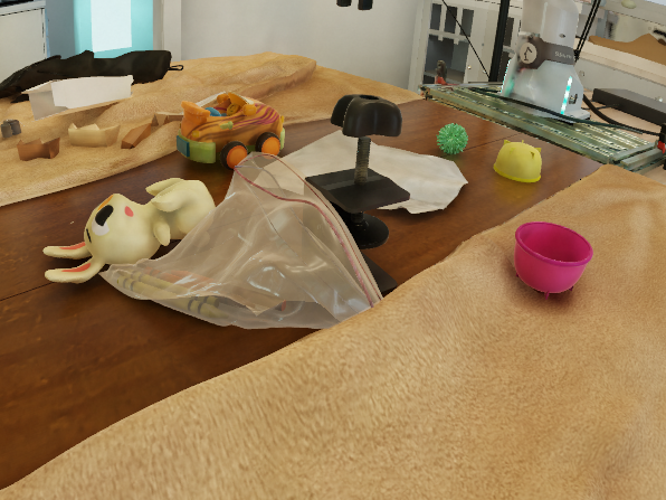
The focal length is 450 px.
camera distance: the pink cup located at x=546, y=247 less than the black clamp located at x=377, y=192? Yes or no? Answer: No.
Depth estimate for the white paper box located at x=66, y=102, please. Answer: The depth is 0.473 meters.
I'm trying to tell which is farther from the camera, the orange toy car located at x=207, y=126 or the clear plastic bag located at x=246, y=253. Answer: Looks like the orange toy car.
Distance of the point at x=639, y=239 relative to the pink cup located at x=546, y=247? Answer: Looks like 0.132 meters.
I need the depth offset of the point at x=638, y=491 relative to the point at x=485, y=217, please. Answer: That's about -0.238 meters.
